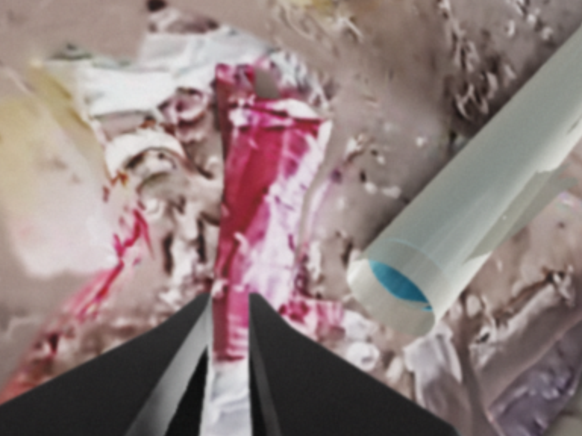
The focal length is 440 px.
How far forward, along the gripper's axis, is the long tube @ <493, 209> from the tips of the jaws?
24.6 centimetres.
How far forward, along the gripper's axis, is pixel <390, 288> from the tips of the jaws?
25.0 centimetres.
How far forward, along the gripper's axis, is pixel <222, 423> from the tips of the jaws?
13.3 centimetres.
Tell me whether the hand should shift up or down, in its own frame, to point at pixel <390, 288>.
Down.
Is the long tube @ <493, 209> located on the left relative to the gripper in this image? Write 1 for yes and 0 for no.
0
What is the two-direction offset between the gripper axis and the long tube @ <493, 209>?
Right: 21.3 centimetres / down: 6.9 centimetres.
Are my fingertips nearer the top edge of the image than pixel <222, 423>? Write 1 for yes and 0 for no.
1.
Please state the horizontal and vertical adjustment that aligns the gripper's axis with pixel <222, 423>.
Left: 1.4 centimetres / down: 19.4 centimetres.
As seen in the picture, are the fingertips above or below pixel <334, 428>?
Above.
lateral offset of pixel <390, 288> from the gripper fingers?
Right: 13.9 centimetres.
